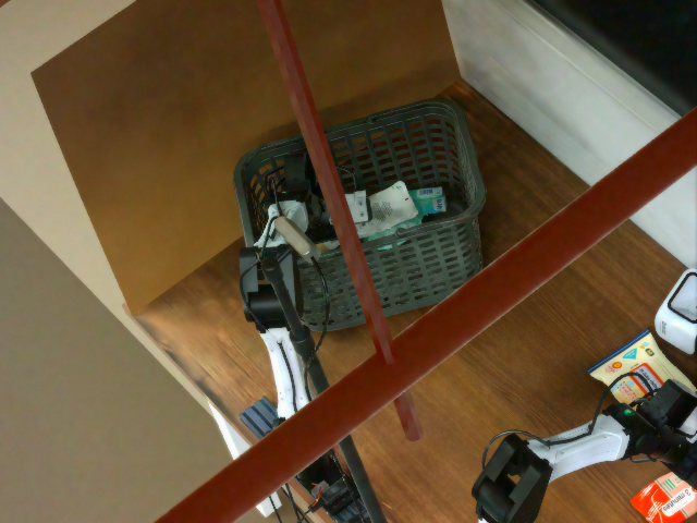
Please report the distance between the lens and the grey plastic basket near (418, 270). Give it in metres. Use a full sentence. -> The grey plastic basket near (418, 270) has a depth from the camera of 4.49 meters.
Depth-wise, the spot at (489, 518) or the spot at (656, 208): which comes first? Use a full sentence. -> Between the spot at (489, 518) and the spot at (656, 208), the one that comes first in depth is the spot at (489, 518).
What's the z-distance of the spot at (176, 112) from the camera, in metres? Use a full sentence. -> Relative to the camera, the spot at (176, 112) sits at a depth of 4.36 meters.
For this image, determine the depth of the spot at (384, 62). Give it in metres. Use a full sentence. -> From the look of it, the spot at (384, 62) is 4.64 meters from the camera.
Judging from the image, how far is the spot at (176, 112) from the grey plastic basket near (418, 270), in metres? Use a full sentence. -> Measured point to point, the spot at (176, 112) and the grey plastic basket near (418, 270) are 0.54 meters apart.
